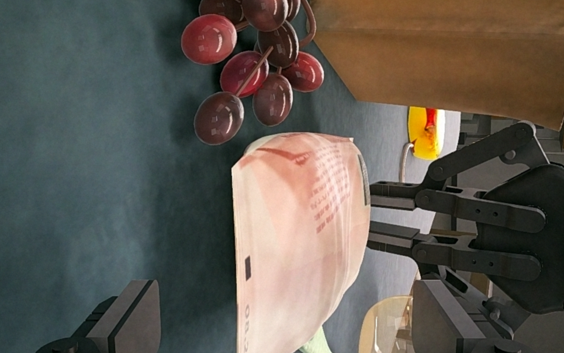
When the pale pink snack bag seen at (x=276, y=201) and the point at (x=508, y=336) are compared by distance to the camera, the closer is the pale pink snack bag seen at (x=276, y=201).
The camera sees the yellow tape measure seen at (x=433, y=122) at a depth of 22.7 inches.
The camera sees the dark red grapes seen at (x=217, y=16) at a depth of 7.1 inches.
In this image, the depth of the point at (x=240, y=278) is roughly 7.0 inches.
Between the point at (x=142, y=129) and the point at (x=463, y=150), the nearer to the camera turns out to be the point at (x=142, y=129).
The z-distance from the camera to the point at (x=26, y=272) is 5.4 inches.
